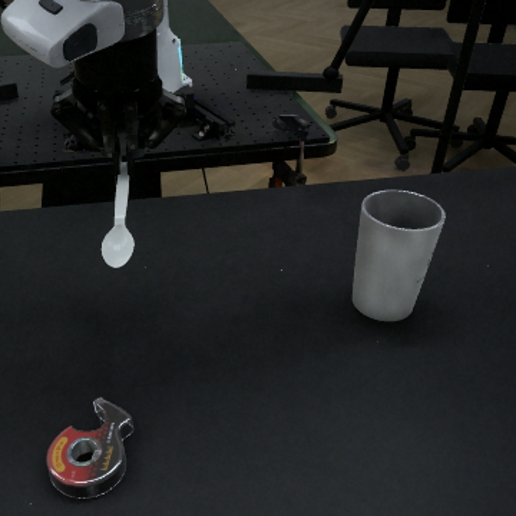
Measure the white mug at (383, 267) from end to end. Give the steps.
Physical size ~ 14.6 cm
Endpoints: (368, 316), (409, 192)
Size in pixels = sqrt((409 - 368)**2 + (316 - 192)**2) = 131 px
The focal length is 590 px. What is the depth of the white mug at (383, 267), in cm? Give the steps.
Depth = focal length * physical size / size in pixels = 590 * 14.6 / 131 = 65.8 cm
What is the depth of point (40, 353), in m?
0.629
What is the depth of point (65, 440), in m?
0.517
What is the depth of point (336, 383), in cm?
59.0
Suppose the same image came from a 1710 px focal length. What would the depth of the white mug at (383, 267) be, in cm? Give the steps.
Depth = focal length * physical size / size in pixels = 1710 * 14.6 / 131 = 190.6 cm
